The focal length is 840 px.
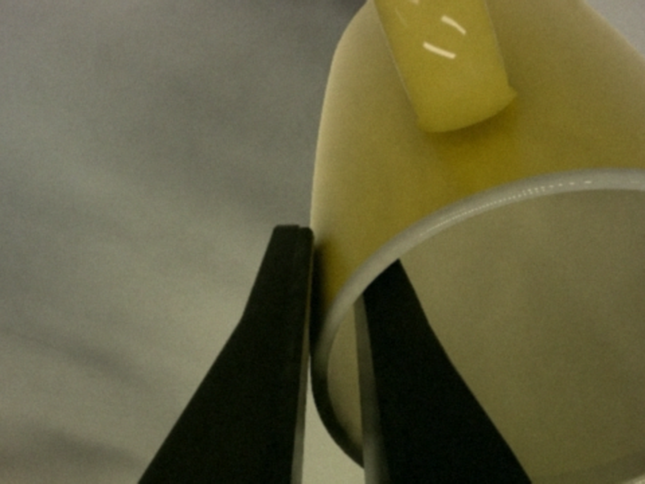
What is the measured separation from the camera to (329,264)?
0.137 meters

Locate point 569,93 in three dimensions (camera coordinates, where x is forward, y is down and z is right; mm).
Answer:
(131, -23, 38)

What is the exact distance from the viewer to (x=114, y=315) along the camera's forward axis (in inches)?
14.18

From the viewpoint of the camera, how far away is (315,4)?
0.872ft

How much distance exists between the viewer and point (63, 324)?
0.365m

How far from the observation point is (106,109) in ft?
0.964

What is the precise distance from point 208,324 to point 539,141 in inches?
10.16

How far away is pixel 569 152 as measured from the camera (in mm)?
119

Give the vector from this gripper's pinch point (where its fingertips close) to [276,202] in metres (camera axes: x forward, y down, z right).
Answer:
(0.160, -0.022, -0.019)

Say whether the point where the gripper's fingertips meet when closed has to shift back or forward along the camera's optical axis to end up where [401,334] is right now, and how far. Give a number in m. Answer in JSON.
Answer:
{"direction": "back", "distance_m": 0.031}

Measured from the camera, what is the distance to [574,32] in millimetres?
151

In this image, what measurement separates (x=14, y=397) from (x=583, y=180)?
1.141ft

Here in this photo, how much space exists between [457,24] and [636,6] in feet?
0.592

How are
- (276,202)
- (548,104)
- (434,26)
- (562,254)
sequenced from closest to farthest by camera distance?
1. (434,26)
2. (548,104)
3. (562,254)
4. (276,202)

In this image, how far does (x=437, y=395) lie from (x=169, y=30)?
0.629 ft

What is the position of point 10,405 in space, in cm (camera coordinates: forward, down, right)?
(40.3, 7.9, -15.1)

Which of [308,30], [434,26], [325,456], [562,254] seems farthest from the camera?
[325,456]

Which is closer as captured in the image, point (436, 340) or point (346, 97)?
point (436, 340)

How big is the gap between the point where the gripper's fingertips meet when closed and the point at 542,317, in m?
0.065

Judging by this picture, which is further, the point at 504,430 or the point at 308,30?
the point at 308,30

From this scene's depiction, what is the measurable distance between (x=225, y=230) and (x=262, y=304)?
0.199m

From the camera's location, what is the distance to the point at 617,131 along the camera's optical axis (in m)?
0.123

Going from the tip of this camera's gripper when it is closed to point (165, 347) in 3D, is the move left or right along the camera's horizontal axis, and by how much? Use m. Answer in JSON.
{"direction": "left", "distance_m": 0.072}

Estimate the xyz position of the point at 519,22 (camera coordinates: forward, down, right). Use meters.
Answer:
(0.153, -0.040, 0.036)

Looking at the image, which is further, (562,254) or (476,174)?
(562,254)

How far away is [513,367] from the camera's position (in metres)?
0.190

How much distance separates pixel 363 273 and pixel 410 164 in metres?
0.019
